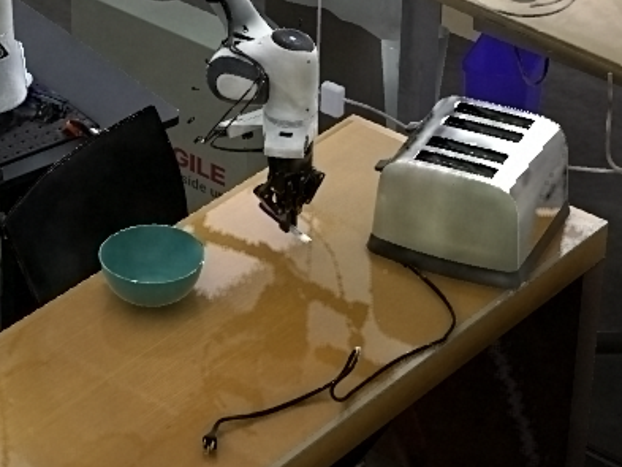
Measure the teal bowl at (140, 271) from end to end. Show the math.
Real span ≈ 16.0 cm
Opposite edges: (101, 265), (202, 265)
Apparent span = 202 - 101 = 101 px
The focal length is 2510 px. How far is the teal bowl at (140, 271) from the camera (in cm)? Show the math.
Distance from the camera = focal length * real span / apparent span = 2510 * 16.0 / 101 = 397.6 cm
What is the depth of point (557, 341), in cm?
433.5
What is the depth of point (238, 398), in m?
3.810
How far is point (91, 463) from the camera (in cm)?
367.2
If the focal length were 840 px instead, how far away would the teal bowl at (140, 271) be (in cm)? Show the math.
Distance from the camera = focal length * real span / apparent span = 840 * 16.0 / 101 = 133.1 cm
